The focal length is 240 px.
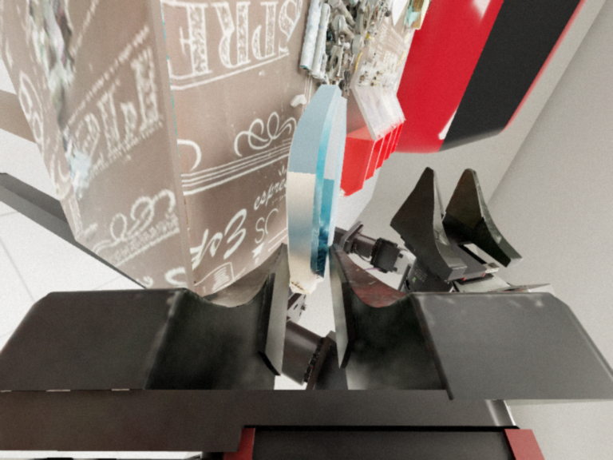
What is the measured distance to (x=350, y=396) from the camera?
0.026 meters

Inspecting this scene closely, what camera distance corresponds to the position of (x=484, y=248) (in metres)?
0.295

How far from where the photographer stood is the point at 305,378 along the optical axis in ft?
0.981

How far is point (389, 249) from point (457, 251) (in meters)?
0.370

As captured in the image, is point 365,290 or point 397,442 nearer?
point 397,442

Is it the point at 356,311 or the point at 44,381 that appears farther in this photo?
the point at 356,311

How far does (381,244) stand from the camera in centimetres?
67.6

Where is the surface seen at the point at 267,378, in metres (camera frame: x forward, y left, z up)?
(0.095, 0.015, -0.058)

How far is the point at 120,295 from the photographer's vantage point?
0.107ft

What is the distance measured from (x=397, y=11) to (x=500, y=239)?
399 millimetres

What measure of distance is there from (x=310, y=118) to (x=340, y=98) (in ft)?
0.245

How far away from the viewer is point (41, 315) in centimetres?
3.1

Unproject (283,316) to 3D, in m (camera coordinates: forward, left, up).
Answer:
(0.120, 0.011, -0.043)

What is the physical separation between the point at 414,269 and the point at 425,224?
7.8cm

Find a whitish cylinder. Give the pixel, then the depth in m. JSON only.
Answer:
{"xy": [314, 10], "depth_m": 0.189}

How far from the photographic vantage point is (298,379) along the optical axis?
29.1 cm

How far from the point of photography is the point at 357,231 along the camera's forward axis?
725 millimetres

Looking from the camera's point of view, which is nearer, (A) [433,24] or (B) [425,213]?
(B) [425,213]
